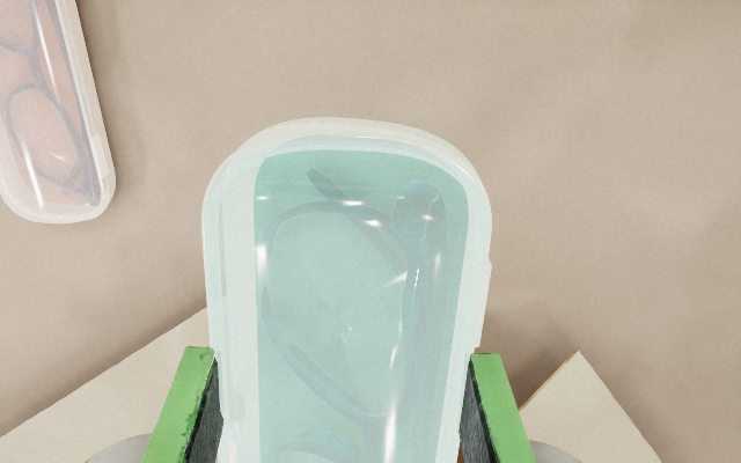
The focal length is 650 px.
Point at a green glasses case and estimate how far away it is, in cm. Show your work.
Pixel: (364, 369)
Endpoints: (206, 289), (488, 289)
Size in pixels = 488 - 206 = 282 px
Actual size ≈ 6.0 cm
Distance = focal length * actual size / size in pixels = 650 * 6.0 / 282 = 13.8 cm
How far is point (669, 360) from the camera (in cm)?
35.6
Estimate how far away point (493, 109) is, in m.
0.30
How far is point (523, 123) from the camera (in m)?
0.31
